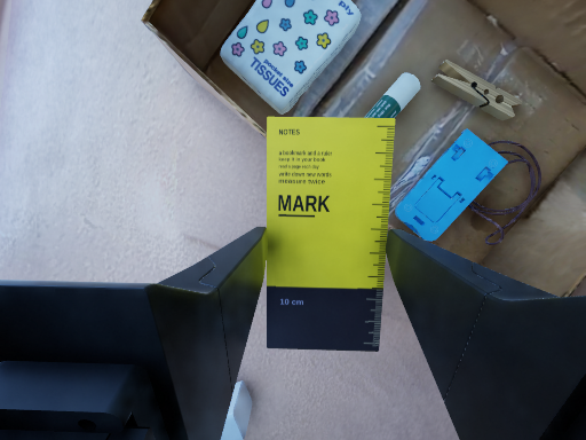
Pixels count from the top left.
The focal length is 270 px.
the white tissue pack located at (x=256, y=50) → the thin dark cord located at (x=532, y=188) length:
216mm
the wooden clothes peg located at (x=468, y=91)–the blue rectangular slab located at (x=440, y=198) distance:
74mm
the blue rectangular slab located at (x=440, y=198) rearward offset from the spot at (x=221, y=305):
131mm
